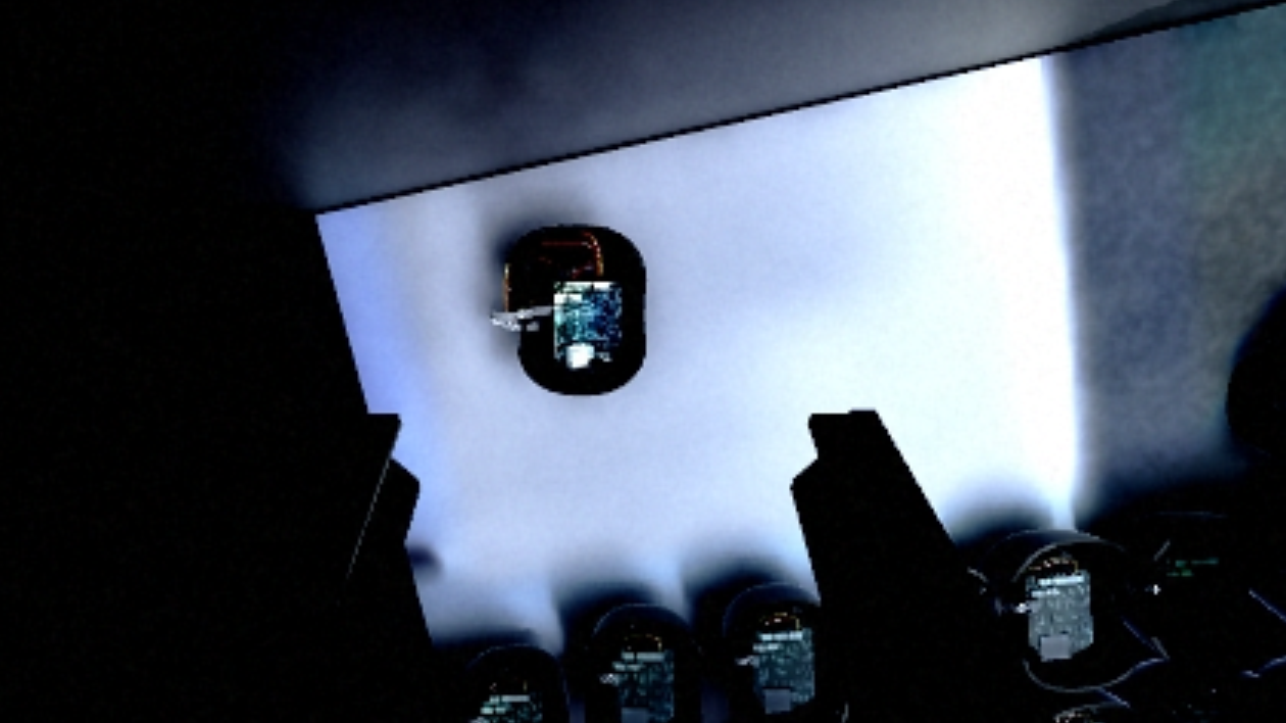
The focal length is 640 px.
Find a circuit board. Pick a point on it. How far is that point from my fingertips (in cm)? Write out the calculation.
Where the fingertips would meet: at (605, 406), depth ~ 13.5 cm
Circuit board: at (577, 320), depth ~ 34.7 cm
Forward = object depth - fingertip depth = 34.7 - 13.5 = 21.2 cm
Right of the fingertips ~ -1.8 cm
Down from the fingertips ~ -2.8 cm
Straight-line distance = sqrt(forward**2 + right**2 + down**2) = sqrt(21.2**2 + (-1.8)**2 + (-2.8)**2) = 21.5 cm
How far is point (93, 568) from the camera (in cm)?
19.3
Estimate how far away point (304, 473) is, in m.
0.106
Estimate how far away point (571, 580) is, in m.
0.404
